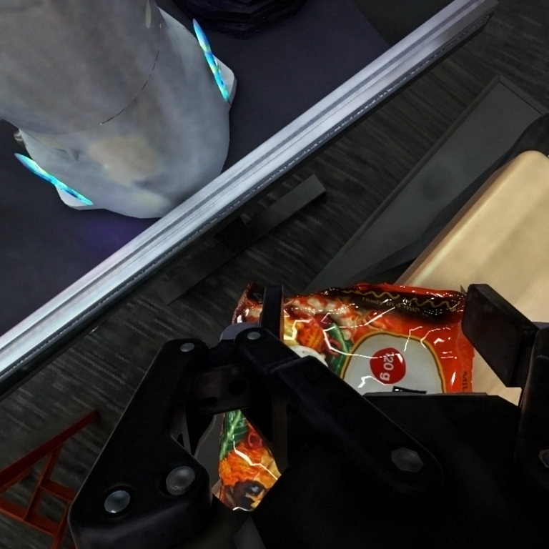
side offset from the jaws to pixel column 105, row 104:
Left by 12.8 centimeters.
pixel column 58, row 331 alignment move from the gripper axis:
Left by 22.7 centimeters, then down by 10.0 centimeters.
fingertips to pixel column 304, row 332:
5.4 centimeters.
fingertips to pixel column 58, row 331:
28.1 centimeters.
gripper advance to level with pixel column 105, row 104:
6.3 centimeters.
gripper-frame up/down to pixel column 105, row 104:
Up by 7.5 centimeters.
